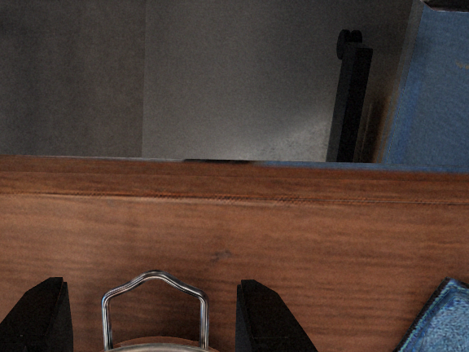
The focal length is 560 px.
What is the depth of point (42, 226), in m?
0.202
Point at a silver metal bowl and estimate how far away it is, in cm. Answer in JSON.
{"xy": [173, 344], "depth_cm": 18.4}
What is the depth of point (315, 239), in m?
0.203
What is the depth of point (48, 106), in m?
0.807
